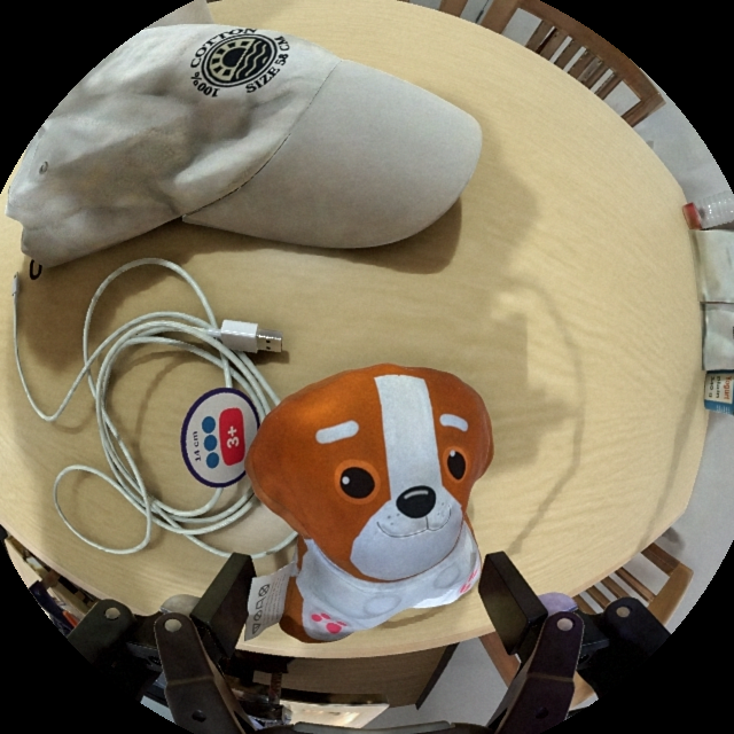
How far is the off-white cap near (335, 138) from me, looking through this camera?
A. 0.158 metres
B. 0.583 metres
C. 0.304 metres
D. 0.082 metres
D
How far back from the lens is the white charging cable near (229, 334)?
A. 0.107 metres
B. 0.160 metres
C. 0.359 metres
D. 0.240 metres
A
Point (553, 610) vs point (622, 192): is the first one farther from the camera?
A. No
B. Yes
A
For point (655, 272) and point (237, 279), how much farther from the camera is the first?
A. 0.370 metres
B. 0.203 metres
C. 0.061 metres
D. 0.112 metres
C
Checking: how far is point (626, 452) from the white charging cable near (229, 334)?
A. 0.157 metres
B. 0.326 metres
B
